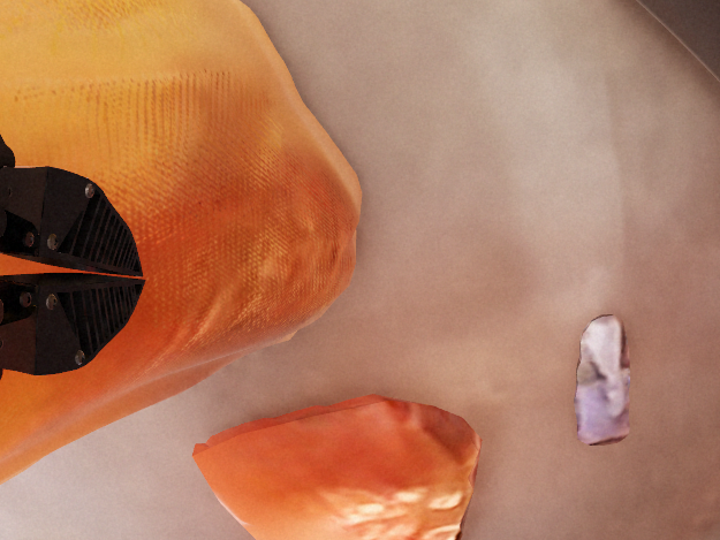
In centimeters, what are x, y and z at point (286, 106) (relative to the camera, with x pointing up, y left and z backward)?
(12.8, 5.8, -41.4)

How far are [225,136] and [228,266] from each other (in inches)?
3.09

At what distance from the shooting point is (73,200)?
0.420 feet

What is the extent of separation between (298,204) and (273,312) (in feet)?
0.247

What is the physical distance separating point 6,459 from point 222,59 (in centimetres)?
26.7

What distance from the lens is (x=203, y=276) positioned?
0.860ft

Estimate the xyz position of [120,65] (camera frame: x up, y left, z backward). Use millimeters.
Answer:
(90, 107, -215)

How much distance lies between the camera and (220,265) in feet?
0.901

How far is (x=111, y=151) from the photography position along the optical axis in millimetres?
202

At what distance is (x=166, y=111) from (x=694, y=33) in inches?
14.72

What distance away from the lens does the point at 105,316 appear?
149 mm

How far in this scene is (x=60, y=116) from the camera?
0.565 feet

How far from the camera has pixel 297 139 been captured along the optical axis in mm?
398

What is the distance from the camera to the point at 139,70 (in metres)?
0.229

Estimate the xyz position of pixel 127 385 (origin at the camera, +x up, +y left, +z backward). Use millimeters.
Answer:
(-56, 109, -239)

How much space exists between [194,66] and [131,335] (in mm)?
158

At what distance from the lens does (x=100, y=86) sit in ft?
0.648

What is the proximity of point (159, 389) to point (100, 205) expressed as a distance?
19.8 cm
